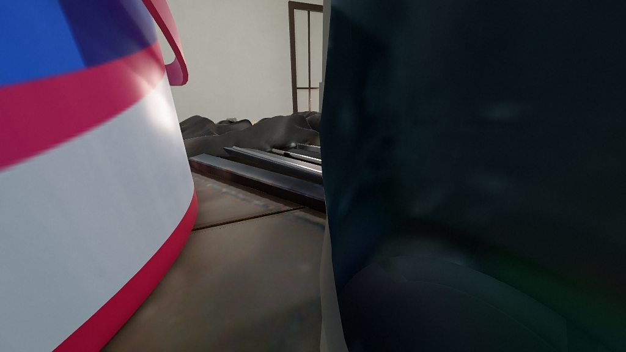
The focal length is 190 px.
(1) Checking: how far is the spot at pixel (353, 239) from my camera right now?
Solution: About 46 mm
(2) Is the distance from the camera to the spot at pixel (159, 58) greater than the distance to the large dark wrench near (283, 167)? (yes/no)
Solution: No
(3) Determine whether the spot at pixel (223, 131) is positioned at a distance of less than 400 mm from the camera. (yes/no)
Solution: Yes
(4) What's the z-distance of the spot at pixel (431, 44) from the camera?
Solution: About 35 mm
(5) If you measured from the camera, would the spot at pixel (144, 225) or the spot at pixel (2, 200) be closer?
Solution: The spot at pixel (2, 200)
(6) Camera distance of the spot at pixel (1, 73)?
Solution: About 27 mm
